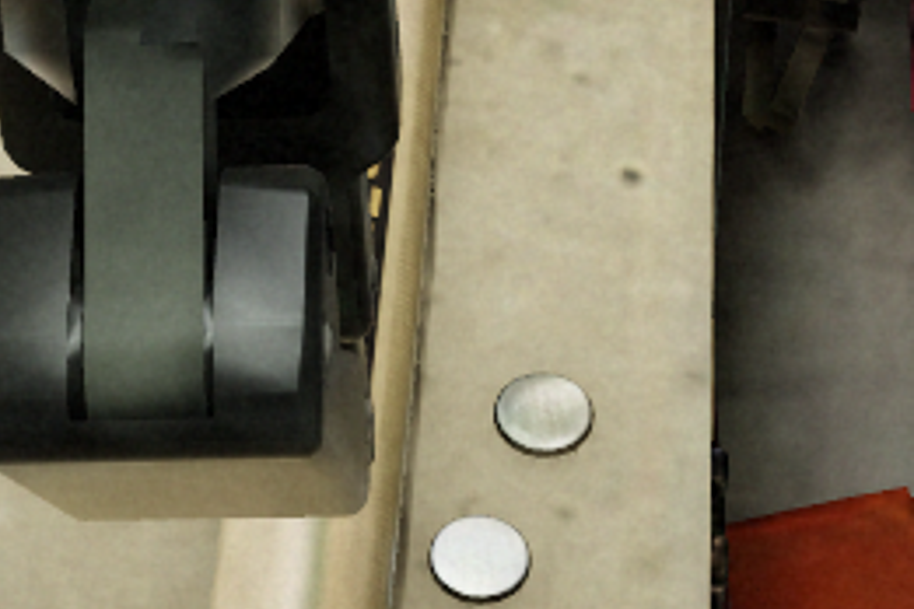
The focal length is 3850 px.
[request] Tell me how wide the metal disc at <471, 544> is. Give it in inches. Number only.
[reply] 0.6
